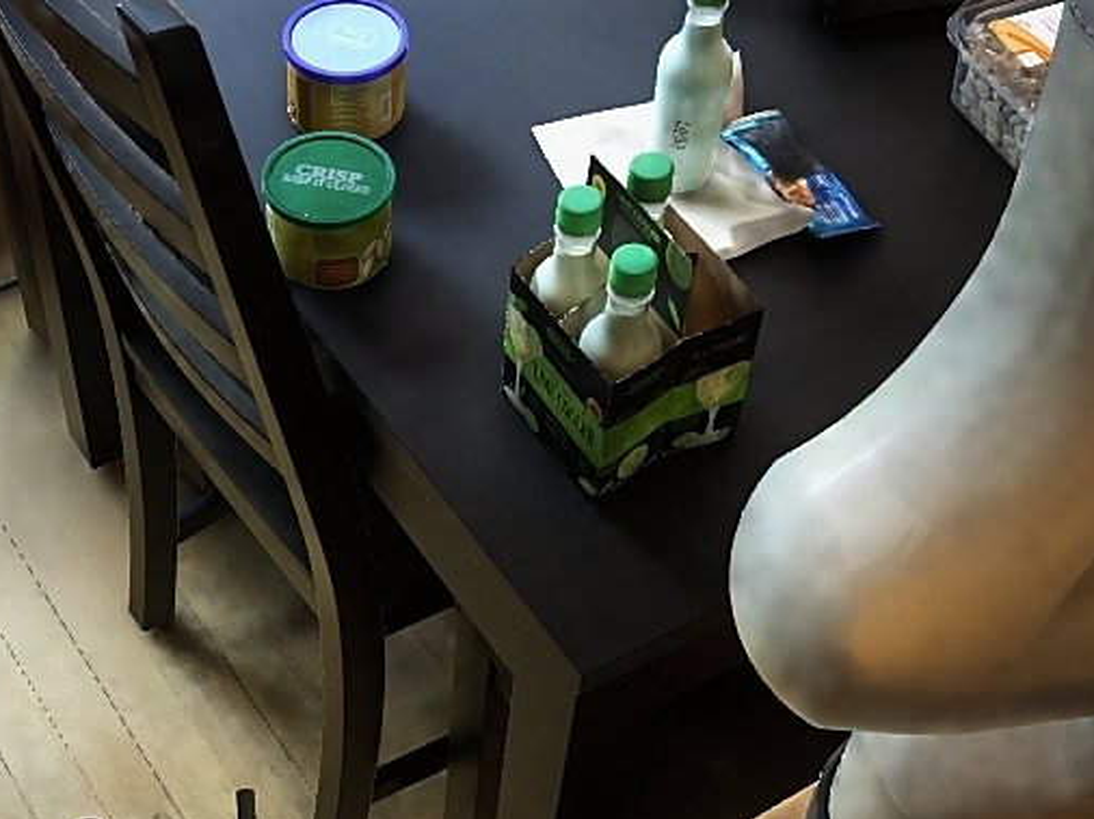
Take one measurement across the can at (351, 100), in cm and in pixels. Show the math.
Actual size ≈ 8.0 cm
Edges: (290, 100), (403, 100)
Size in the image = 403 - 290 = 113 px
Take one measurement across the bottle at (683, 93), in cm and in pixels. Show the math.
Actual size ≈ 4.7 cm
Edges: (655, 89), (726, 99)
Size in the image = sqrt((726 - 655)^2 + (99 - 89)^2) = 72 px
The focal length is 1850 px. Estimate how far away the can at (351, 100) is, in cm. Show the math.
Depth = focal length * actual size / size in the image = 1850 * 8.0 / 113 = 131.0 cm
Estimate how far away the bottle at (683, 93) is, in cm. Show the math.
Depth = focal length * actual size / size in the image = 1850 * 4.7 / 72 = 120.8 cm
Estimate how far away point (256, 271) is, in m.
1.104
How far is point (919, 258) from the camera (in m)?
1.237
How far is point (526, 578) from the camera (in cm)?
110.0
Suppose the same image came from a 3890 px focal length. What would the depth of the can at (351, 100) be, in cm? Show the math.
Depth = focal length * actual size / size in the image = 3890 * 8.0 / 113 = 275.4 cm
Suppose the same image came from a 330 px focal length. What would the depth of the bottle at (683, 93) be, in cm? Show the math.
Depth = focal length * actual size / size in the image = 330 * 4.7 / 72 = 21.5 cm
